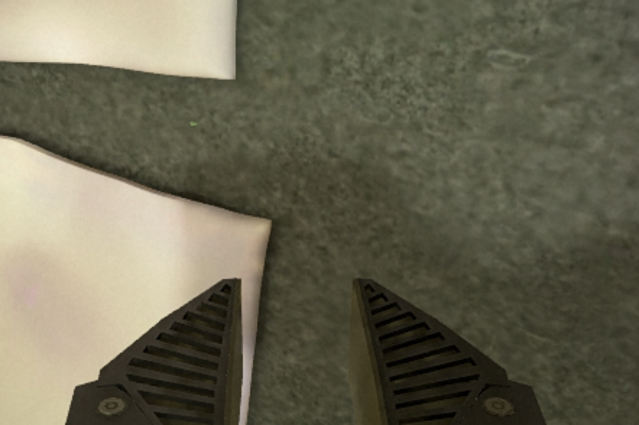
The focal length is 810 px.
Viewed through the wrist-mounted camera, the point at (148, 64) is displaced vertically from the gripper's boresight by 16 millimeters up.
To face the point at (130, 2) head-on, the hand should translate 66 millimeters to the left and 42 millimeters up.
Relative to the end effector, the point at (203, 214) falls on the left.
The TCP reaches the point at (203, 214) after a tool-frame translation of 37 millimeters to the left, 52 millimeters down and 186 millimeters forward.
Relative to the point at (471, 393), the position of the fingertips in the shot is higher.
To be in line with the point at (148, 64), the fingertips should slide 60 millimeters to the left.
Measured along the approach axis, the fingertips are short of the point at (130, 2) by 200 millimeters.
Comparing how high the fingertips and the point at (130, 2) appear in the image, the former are lower.
